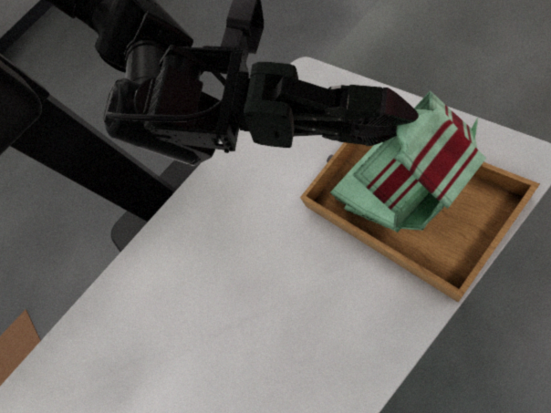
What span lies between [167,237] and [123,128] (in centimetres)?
35.9

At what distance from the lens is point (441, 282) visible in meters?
0.437

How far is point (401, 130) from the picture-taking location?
0.332 meters

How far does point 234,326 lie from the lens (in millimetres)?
564

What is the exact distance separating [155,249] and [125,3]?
45.2 centimetres

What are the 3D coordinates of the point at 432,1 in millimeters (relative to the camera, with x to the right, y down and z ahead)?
(868, -1123, 1803)

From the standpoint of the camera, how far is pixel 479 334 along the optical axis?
106.6 cm

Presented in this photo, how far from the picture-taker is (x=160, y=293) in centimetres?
65.6

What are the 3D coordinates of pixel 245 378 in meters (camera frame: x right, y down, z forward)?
(-0.048, 0.283, 0.517)

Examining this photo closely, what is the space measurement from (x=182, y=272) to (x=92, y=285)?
0.240m

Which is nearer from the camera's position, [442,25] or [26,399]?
[26,399]

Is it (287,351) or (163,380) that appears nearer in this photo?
(287,351)

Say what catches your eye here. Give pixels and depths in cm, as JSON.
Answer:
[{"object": "hand towel", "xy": [429, 169], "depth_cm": 33.8}]

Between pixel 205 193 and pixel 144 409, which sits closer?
pixel 144 409

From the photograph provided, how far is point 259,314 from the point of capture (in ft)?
1.827

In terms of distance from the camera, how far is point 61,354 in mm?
682

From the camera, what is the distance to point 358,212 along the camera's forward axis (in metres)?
0.541

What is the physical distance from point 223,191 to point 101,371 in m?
0.429
